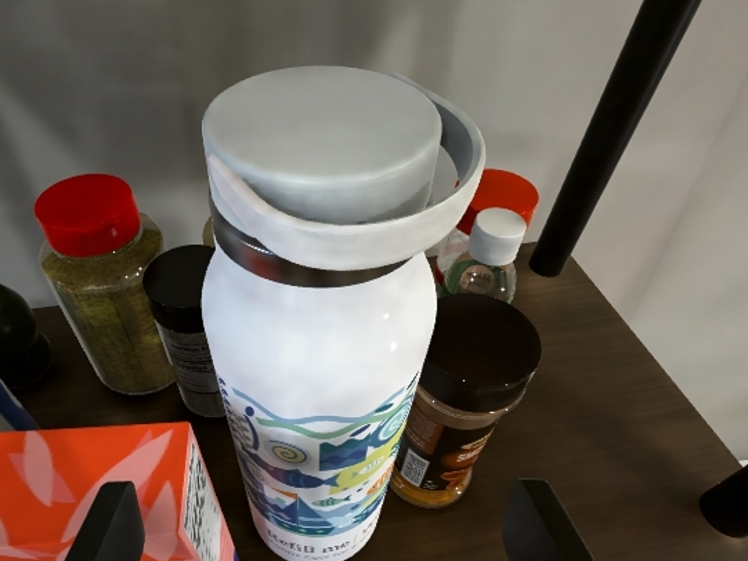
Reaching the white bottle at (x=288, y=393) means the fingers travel 0.9 centimeters left, 0.9 centimeters up and 2.1 centimeters forward.
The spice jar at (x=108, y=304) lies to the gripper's left.
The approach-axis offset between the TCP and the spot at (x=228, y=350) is 2.9 centimeters.
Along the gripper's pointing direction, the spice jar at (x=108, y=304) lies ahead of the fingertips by 16.5 centimeters.
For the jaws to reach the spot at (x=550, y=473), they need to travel 15.6 centimeters right, 14.3 centimeters down and 14.6 centimeters forward.
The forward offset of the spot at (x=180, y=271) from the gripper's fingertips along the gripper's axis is 16.6 centimeters.
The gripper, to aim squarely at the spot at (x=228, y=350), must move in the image up.
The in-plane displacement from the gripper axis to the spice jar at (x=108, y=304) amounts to 11.9 centimeters left and 3.1 centimeters down.
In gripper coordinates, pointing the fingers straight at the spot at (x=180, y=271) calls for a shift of 7.5 centimeters left and 1.0 centimeters down.
